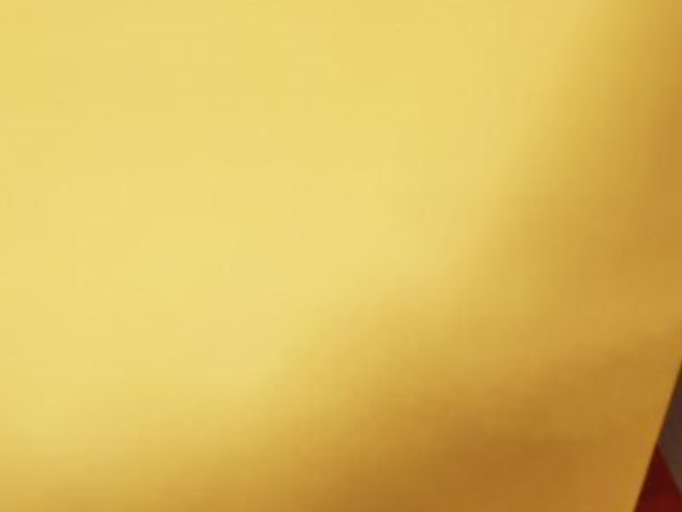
Is the point at (140, 166) out past 15 cm from the camera? Write 1 for yes and 0 for no.
0
how far is it the point at (384, 245) to the point at (34, 195)
around 2.4 cm
Estimate, in the real 3D scene, the distance from the point at (657, 404) to the point at (140, 166).
around 4.2 cm
How far away from the viewer does the point at (407, 446) sit?
around 7.5 cm
Find the depth of the point at (179, 338).
around 6.9 cm
How far into the scene is the point at (384, 245), counting from the camera?
around 6.9 cm
Can you tell how far the point at (34, 195) is from the camera?
around 6.4 cm
The point at (208, 320) is how far from the camera?
around 6.9 cm
